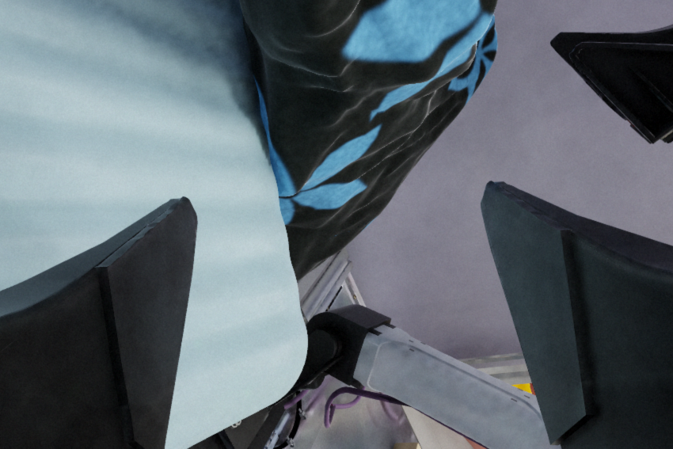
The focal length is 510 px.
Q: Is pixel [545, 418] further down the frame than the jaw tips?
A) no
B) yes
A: B
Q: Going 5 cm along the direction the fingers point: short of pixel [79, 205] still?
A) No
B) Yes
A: A
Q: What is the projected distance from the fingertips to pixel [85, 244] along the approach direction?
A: 0.8 cm
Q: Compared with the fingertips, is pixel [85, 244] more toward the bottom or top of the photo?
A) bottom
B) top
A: A
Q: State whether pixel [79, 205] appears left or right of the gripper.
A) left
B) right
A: A
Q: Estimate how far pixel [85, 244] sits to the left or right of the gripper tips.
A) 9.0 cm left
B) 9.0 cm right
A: A
